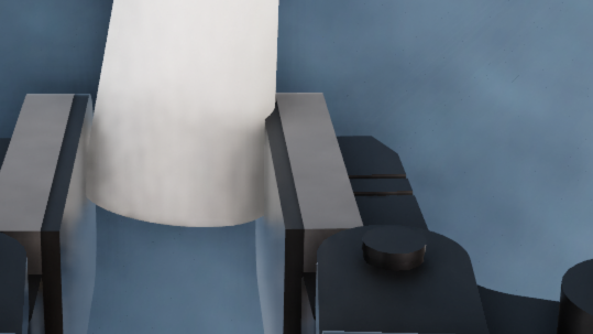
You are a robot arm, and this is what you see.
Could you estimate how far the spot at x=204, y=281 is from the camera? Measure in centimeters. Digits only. 18.6
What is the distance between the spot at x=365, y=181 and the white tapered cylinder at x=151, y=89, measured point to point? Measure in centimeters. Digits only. 2.3
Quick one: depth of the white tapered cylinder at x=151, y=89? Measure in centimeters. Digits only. 14.0
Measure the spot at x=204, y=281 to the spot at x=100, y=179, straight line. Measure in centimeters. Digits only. 4.4
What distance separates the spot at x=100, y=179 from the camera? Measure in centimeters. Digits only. 14.5
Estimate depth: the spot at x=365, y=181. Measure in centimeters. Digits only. 14.2
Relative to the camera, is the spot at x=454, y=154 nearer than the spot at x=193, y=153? nope
